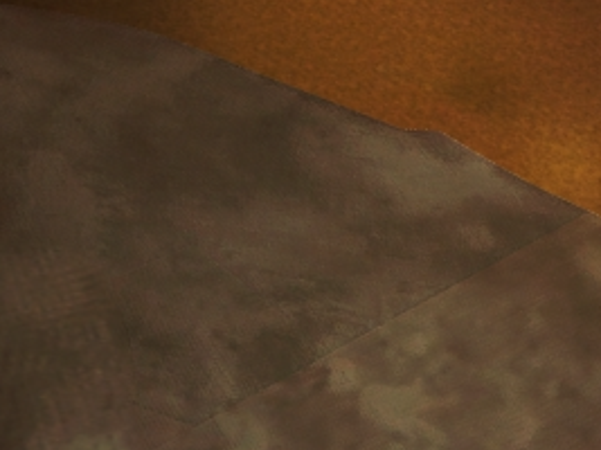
Q1. Which is nearer to the camera, would you say: the spot at pixel x=295, y=194 or the spot at pixel x=262, y=50? Tell me briefly.
A1. The spot at pixel x=295, y=194, I think.

Q2. Which is nearer to the camera, would you say: the spot at pixel x=187, y=3 or the spot at pixel x=595, y=320? Tell me briefly.
A2. The spot at pixel x=595, y=320, I think.

Q3. Which is nearer to the camera, would you say: the spot at pixel x=190, y=424 or the spot at pixel x=478, y=185? Tell me briefly.
A3. The spot at pixel x=190, y=424, I think.

Q4. What's the distance to the spot at pixel x=50, y=102 from the camera position? No need to be exact. Tell me briefly.
A4. Around 0.44 meters.

Q5. What's the straight distance from the spot at pixel x=595, y=320 over to the spot at pixel x=190, y=424? No need to be exact. Tell me briefly.
A5. Estimated: 0.13 meters.

